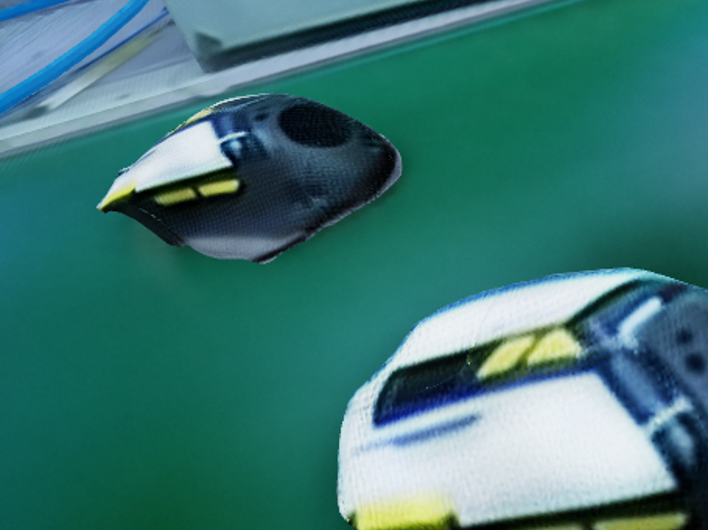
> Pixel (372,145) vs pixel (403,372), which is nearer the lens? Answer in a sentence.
Of pixel (372,145) and pixel (403,372), the lower depth value goes to pixel (403,372).
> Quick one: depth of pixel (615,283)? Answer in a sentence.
The distance between the camera and pixel (615,283) comes out to 0.138 m.
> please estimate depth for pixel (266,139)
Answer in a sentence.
Along the camera's viewing axis, pixel (266,139) is 0.251 m out.
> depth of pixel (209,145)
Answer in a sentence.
Along the camera's viewing axis, pixel (209,145) is 0.254 m out.
